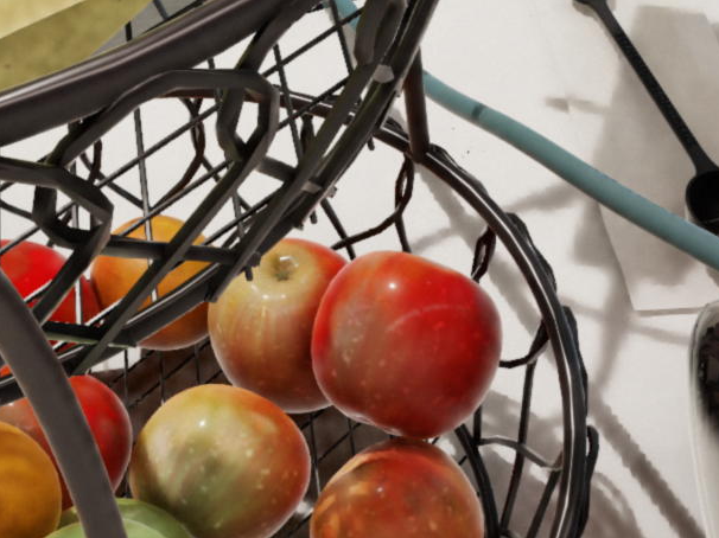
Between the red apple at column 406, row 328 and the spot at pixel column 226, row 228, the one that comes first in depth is the spot at pixel column 226, row 228.
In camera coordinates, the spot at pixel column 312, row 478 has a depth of 53.6 cm.
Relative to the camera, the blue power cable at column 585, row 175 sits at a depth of 42.8 cm.
